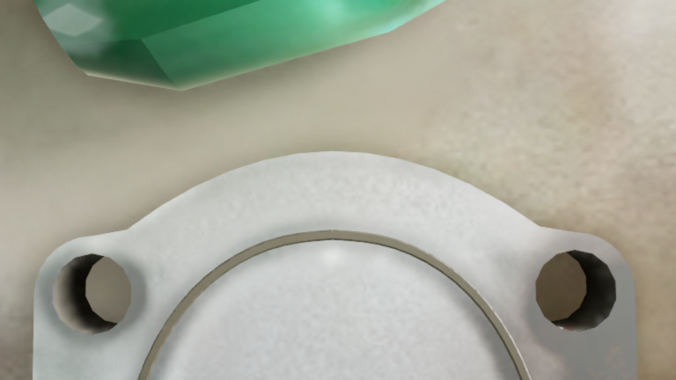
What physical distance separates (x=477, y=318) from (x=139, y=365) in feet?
0.145

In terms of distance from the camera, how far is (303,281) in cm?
10.3

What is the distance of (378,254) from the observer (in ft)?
0.338

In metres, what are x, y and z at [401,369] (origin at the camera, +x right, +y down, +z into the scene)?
(0.008, 0.023, 0.102)

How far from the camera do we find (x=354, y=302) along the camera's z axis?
0.103 meters

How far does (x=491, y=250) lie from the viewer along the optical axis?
103 millimetres

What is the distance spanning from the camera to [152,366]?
102mm

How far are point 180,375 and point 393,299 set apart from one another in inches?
1.15

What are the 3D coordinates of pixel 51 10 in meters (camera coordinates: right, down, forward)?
(-0.036, -0.023, 0.099)

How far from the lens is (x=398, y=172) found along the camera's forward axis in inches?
4.08

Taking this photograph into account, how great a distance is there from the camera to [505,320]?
102mm

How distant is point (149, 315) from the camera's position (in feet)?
0.338

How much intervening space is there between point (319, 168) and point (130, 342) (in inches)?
1.32

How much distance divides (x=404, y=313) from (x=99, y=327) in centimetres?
4.2

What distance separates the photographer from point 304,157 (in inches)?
4.09

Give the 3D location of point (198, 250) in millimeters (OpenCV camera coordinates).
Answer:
(-18, 8, 103)

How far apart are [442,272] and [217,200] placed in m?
0.031

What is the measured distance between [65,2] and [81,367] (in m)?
0.047
